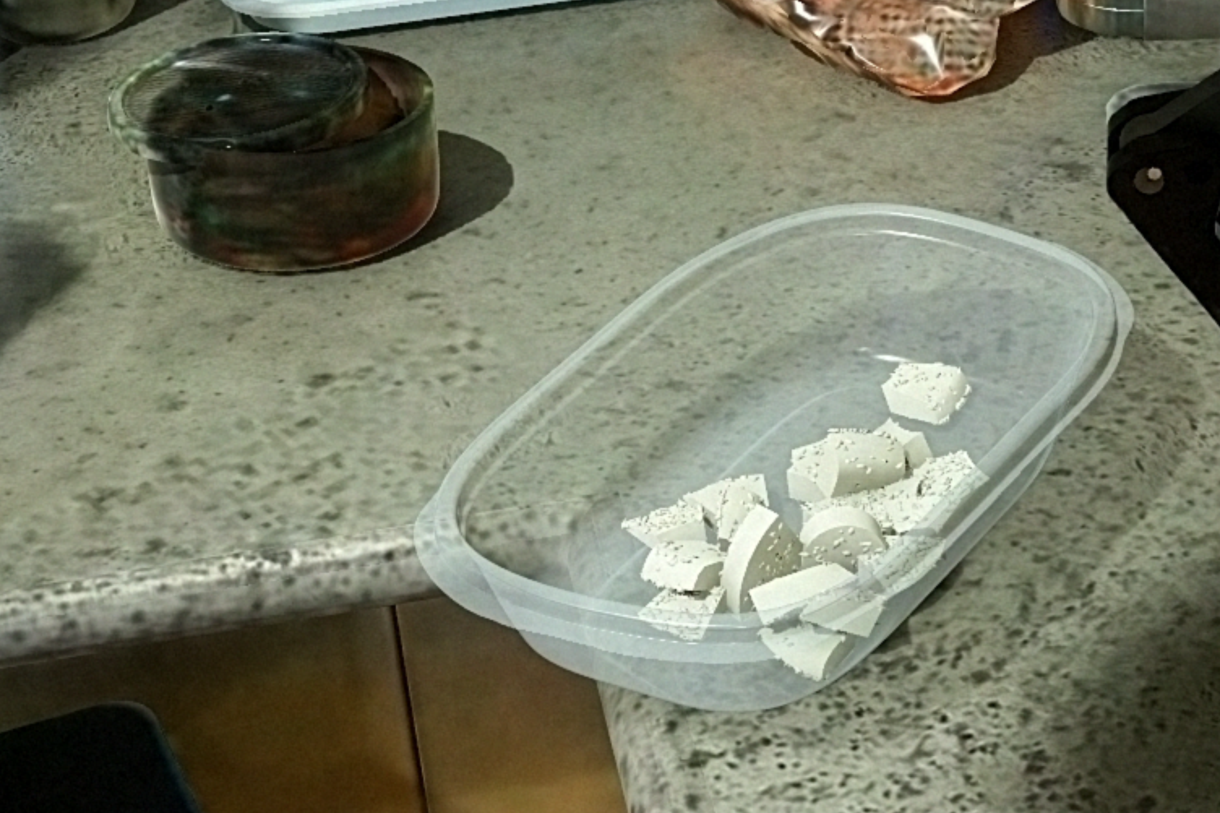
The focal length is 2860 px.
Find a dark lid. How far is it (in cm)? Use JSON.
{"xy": [227, 98], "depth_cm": 109.5}
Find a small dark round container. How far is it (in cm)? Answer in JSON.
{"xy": [297, 211], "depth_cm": 106.4}
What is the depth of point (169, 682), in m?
0.970
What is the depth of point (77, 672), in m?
0.961
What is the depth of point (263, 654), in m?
0.971
